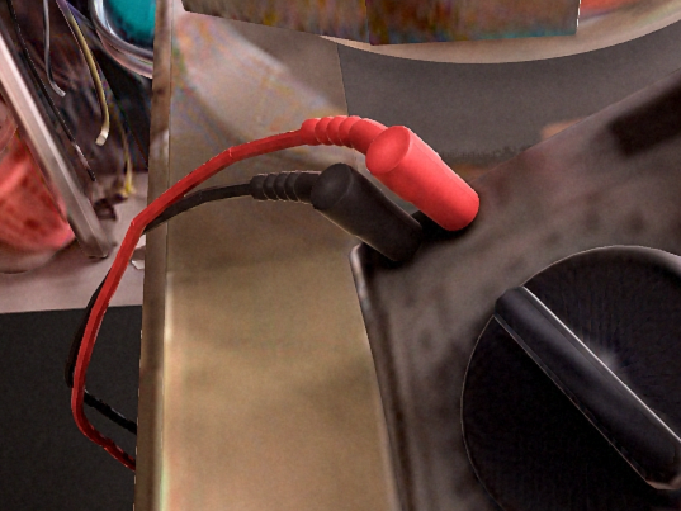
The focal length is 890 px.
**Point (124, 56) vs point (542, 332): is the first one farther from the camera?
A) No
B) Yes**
B) Yes

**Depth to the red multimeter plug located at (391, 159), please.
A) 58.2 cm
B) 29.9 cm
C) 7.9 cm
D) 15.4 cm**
D) 15.4 cm

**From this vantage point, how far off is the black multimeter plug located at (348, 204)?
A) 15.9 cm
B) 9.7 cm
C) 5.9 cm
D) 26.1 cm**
A) 15.9 cm

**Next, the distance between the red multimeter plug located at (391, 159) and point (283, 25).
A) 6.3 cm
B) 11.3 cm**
A) 6.3 cm

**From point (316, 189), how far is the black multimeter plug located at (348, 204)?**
0.8 cm

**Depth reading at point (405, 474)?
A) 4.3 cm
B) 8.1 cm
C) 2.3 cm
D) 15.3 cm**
D) 15.3 cm

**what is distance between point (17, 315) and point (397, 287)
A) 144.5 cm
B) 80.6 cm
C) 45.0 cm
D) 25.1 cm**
B) 80.6 cm

